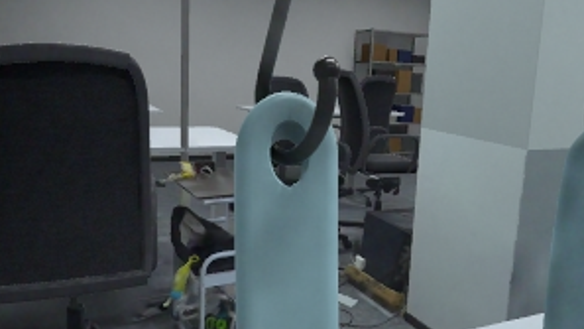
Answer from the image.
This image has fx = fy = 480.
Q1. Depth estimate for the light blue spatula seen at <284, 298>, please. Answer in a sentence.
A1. Measured from the camera, the light blue spatula seen at <284, 298> is 0.1 metres away.

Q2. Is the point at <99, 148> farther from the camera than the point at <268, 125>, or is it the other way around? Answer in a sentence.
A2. In terms of distance to the camera, between the point at <99, 148> and the point at <268, 125> the larger belongs to the point at <99, 148>.

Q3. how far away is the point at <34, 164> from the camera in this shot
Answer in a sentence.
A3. From the viewpoint of this photo, the point at <34, 164> is 1.3 metres away.

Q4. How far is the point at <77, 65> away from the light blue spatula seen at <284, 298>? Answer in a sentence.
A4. In the real scene, the point at <77, 65> and the light blue spatula seen at <284, 298> are separated by 1.3 metres, point to point.

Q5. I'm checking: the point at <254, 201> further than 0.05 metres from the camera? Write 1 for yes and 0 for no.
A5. 1

